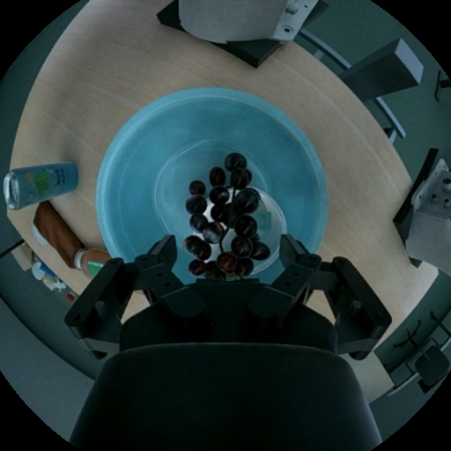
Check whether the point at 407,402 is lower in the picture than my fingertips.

Yes.

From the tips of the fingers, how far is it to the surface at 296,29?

About 28.1 centimetres.

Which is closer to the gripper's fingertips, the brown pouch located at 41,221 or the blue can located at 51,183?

The blue can.

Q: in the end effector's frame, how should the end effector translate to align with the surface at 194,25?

4.0 centimetres left, then 24.6 centimetres up.

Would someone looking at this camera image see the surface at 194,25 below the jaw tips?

No.

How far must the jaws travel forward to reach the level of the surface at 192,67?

About 9.3 centimetres.

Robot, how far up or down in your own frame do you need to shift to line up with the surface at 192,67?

20.0 centimetres up.

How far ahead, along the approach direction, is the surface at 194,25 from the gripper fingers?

About 5.4 centimetres.

